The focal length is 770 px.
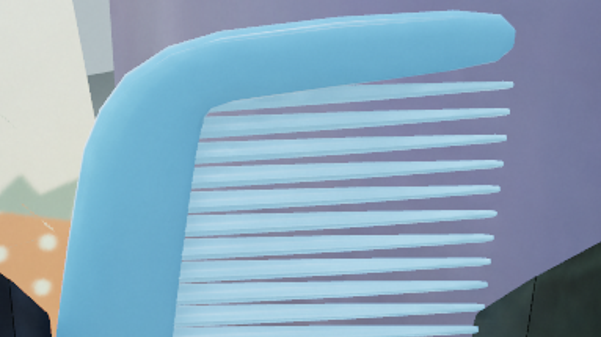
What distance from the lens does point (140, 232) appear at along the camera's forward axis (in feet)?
0.276

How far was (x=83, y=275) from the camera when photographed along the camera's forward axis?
0.086 m

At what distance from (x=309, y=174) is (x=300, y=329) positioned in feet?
0.066

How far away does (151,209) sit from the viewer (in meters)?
0.083

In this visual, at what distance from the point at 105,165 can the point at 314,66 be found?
0.024 metres

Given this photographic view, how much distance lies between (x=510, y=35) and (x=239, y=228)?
3.5 centimetres

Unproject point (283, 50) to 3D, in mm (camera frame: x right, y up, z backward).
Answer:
(-2, 12, -78)

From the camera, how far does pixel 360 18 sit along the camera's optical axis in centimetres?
7.9

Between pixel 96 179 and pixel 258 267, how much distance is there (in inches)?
0.82

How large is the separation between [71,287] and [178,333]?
0.014m

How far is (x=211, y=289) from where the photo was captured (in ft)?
0.293

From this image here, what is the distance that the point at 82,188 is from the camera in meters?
0.082

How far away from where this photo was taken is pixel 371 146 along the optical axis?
0.084 m

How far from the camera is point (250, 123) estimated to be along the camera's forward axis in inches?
3.23

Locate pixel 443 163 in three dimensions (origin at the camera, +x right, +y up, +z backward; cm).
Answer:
(1.5, 0.1, -8.6)

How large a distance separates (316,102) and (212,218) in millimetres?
18

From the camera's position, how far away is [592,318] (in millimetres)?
68

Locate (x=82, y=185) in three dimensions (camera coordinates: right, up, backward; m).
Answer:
(-0.024, -0.002, -0.082)
